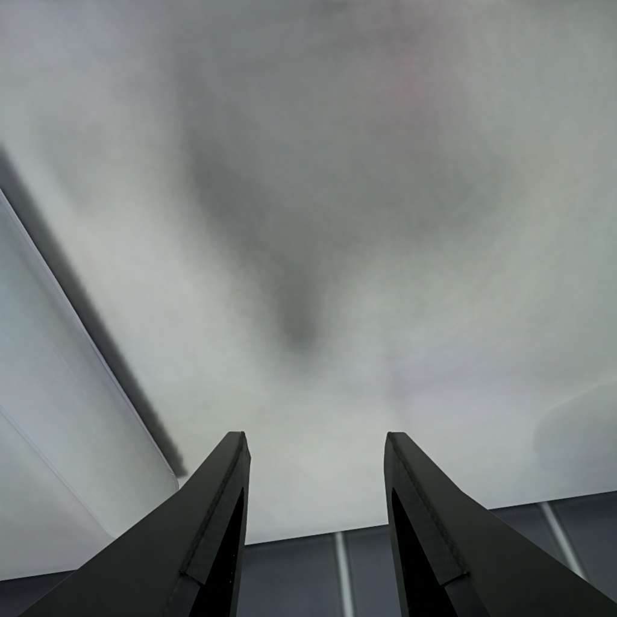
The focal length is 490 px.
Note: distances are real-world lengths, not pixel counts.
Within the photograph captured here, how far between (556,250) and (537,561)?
0.604ft

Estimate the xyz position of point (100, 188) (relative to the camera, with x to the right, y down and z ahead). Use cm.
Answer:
(-8.3, -4.8, 19.8)

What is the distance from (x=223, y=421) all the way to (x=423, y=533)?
212 mm

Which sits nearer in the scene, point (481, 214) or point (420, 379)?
point (481, 214)

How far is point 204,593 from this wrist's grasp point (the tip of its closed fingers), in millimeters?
43

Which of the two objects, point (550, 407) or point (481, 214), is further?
point (550, 407)

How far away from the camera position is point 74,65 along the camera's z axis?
0.170 meters

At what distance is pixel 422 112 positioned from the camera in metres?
0.186

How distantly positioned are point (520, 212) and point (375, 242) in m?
0.064

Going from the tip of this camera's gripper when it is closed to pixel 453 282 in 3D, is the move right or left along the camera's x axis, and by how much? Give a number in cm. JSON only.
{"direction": "right", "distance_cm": 6.7}

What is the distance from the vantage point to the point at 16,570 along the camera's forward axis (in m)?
0.390

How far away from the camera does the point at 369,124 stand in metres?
0.188

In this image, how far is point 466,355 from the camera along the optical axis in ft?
0.874

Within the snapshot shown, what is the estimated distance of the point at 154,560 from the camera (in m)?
0.075

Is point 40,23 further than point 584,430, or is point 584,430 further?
point 584,430

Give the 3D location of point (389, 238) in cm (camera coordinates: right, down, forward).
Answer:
(3.6, -3.1, 21.9)

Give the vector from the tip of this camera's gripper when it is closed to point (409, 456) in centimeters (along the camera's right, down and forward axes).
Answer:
(2.1, -0.4, -2.0)

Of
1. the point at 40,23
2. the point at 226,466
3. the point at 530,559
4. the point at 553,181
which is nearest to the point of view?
the point at 530,559

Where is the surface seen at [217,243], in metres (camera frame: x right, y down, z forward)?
(-0.040, -0.028, 0.216)

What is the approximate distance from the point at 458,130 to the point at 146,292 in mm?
153

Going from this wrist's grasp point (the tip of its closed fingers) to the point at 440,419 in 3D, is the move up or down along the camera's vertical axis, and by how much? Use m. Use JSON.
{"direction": "down", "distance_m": 0.028}

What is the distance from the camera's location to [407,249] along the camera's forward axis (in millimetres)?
223

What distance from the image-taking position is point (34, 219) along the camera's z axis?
20.5cm

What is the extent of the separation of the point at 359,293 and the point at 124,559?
0.176 m

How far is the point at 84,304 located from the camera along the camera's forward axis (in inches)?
9.18

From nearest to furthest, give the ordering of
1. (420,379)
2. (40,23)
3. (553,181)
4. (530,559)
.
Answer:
(530,559)
(40,23)
(553,181)
(420,379)

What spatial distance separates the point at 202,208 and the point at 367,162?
70 mm
